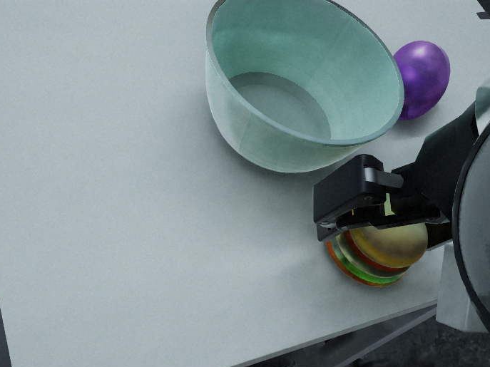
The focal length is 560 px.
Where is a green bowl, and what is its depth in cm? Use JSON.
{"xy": [276, 83], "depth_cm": 50.9}
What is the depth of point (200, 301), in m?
0.38
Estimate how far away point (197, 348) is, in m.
0.36
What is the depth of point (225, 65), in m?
0.47
